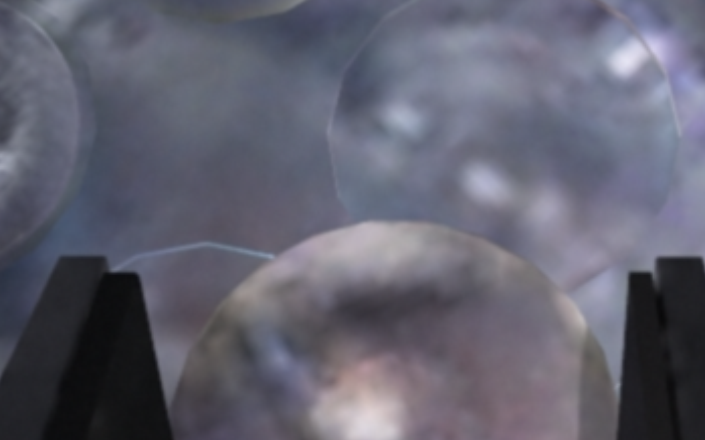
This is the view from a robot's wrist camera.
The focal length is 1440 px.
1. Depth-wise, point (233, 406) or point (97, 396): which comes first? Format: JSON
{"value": "point (97, 396)"}
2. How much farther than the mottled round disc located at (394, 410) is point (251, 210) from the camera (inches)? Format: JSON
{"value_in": 2.7}
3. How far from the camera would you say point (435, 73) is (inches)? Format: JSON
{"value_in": 8.4}
